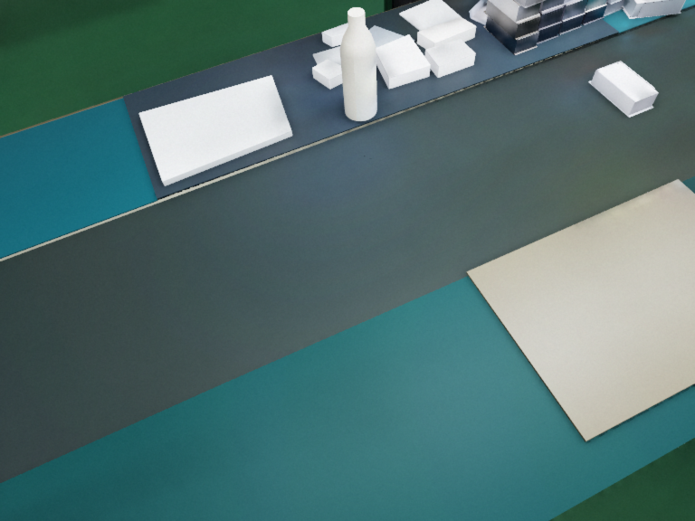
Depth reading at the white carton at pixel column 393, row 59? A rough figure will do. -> Maybe 97 cm.
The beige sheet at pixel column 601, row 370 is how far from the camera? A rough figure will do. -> About 64 cm.
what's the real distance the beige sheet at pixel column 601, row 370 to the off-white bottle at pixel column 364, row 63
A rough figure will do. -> It comes to 56 cm.
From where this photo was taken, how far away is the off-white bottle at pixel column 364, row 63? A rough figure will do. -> The off-white bottle at pixel column 364, row 63 sits about 82 cm away.
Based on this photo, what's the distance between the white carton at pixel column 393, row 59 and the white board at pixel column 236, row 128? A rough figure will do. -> About 32 cm, straight-line.
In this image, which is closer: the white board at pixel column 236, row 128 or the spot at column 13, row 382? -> The nearer one is the spot at column 13, row 382.
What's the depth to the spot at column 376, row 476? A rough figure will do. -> 59 cm or so.
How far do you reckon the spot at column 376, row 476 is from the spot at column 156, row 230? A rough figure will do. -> 51 cm or so.
